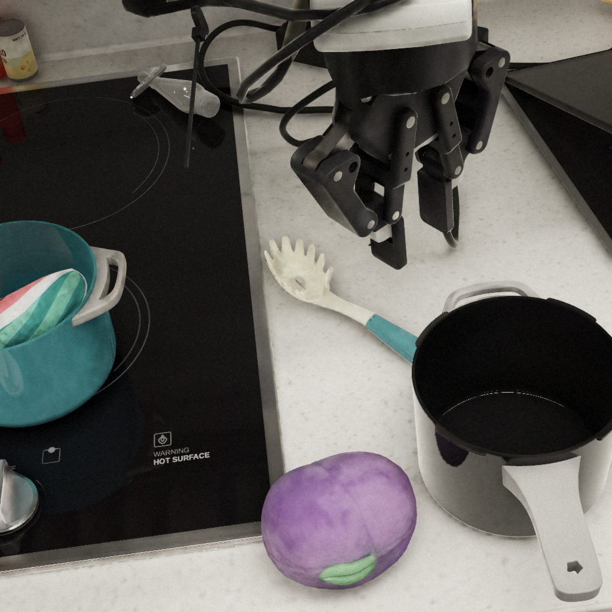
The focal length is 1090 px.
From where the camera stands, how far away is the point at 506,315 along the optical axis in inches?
24.62

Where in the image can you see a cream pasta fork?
(402, 340)

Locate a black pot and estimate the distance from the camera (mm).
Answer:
(483,363), 651 mm

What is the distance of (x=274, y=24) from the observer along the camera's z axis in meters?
0.992

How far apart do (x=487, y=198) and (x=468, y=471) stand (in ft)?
0.965

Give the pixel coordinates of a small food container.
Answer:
(18,52)

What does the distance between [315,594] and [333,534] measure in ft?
0.188

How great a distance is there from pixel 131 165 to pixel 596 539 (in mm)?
465

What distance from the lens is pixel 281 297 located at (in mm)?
747

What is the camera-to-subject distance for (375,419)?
2.183 ft

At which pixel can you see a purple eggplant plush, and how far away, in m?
(327, 502), 0.550 m

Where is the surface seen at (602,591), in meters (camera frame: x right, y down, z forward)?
(0.156, 0.150, 0.572)

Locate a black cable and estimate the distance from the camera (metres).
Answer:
[271,107], 0.888 metres

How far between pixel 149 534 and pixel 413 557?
0.490 feet

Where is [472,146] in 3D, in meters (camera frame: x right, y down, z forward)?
(0.091, -0.087, 0.592)

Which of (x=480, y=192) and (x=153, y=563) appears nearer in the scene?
(x=153, y=563)

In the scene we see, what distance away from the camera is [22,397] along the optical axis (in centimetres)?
64.7

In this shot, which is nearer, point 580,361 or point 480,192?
point 580,361

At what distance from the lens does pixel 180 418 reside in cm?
67.4

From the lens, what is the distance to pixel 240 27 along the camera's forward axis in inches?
39.02

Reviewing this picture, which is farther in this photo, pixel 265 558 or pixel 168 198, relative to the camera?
pixel 168 198

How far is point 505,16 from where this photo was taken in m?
0.973
